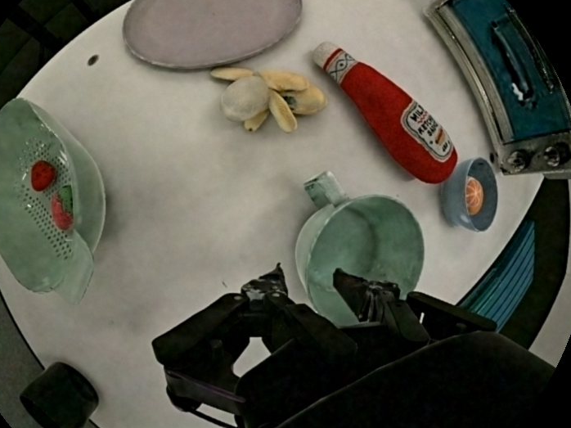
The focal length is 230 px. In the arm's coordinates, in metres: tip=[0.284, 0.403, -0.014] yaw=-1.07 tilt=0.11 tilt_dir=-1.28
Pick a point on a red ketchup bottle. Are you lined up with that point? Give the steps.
Red ketchup bottle: at (364, 86)
Where the gripper would land: (301, 267)
Offset right in the image ~ 0.068 m
Offset up in the image ~ 0.199 m
Image right, in the arm's axes = (cos(yaw), sin(yaw)) = (cos(-1.07), sin(-1.07)) = (0.480, -0.877)
Image up, in the arm's axes = (-sin(yaw), cos(yaw)) = (0.877, 0.480)
Move = offset right * image right + offset up * image up = 0.068 * (0.480, -0.877) + 0.199 * (0.877, 0.480) = (0.207, 0.036) m
Goal = tip + move = (0.284, 0.403) + (0.207, 0.036) = (0.491, 0.439) m
Length of the move = sqrt(0.207**2 + 0.036**2) = 0.210 m
Lined up (within 0.02 m)? 0.210 >= 0.02, so no
